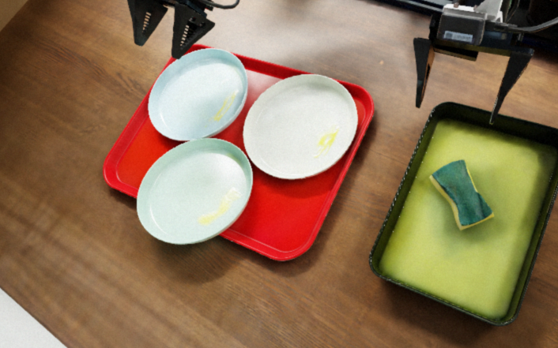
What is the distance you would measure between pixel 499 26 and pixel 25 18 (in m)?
1.041

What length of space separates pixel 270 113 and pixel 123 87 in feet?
1.045

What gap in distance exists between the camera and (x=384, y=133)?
683 mm

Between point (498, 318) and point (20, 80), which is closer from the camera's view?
point (498, 318)

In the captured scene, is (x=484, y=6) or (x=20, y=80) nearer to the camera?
(x=484, y=6)

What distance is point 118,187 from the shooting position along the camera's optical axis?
0.783 m

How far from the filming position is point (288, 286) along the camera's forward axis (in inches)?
25.10

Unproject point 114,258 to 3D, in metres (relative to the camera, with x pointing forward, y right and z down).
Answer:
(0.752, -0.256, 0.134)

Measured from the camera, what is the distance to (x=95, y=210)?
2.638 feet

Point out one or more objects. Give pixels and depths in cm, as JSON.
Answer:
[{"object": "white plate", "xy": [278, 127], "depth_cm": 74.3}, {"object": "black tray", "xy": [427, 230], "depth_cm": 59.1}, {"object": "light blue plate", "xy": [193, 104], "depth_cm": 82.1}, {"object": "pale green plate", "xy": [189, 176], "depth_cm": 75.2}]

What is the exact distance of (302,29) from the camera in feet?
2.688

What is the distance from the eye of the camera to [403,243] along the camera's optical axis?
59.6 centimetres

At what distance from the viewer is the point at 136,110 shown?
839 millimetres

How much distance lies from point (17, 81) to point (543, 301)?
104.2cm

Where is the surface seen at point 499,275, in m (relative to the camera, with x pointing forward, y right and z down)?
(0.539, 0.275, 0.127)

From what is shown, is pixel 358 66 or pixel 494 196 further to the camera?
pixel 358 66

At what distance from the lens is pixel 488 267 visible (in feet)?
1.796

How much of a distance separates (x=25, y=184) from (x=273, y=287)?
52.5 centimetres
